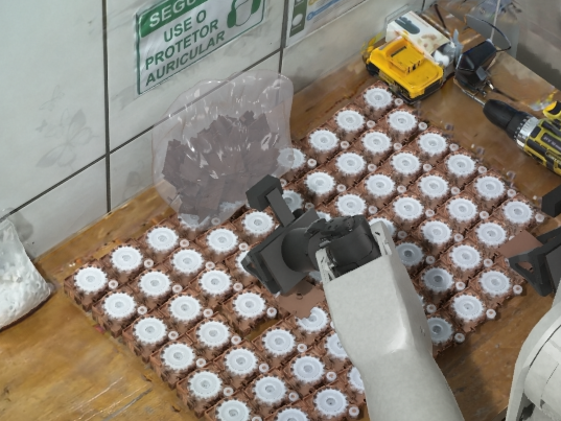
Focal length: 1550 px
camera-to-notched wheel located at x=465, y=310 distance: 2.1 m.
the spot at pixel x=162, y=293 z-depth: 2.1 m.
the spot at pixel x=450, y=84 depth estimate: 2.4 m.
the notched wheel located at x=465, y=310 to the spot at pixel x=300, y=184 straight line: 0.3 m.
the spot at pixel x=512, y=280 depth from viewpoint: 2.2 m.
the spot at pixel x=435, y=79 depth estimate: 2.4 m.
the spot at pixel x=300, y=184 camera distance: 2.2 m.
